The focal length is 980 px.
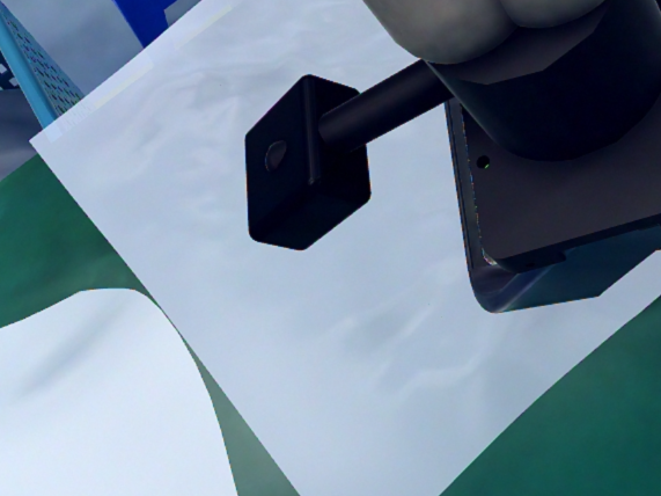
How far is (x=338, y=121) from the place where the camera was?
0.292 metres

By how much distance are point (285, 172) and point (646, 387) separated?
0.770 ft

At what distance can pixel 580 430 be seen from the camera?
452 millimetres

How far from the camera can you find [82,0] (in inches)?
67.52

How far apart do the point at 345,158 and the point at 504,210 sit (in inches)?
2.07

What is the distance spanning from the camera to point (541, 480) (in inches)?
17.60

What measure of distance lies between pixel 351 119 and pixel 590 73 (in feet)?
0.251

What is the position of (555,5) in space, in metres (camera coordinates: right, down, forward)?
(0.051, -0.055, 0.223)

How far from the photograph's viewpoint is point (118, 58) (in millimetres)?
1636

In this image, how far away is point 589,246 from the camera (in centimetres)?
37.6

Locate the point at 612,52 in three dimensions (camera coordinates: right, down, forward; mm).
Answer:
(67, -47, 236)

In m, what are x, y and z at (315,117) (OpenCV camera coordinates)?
(-0.005, -0.039, 0.298)

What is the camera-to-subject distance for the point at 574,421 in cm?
45.4

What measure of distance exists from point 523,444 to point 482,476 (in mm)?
25

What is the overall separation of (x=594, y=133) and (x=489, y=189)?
1.35 inches

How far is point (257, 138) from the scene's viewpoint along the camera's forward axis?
0.323 m

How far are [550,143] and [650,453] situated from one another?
230 mm

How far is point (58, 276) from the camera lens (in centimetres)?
56.8
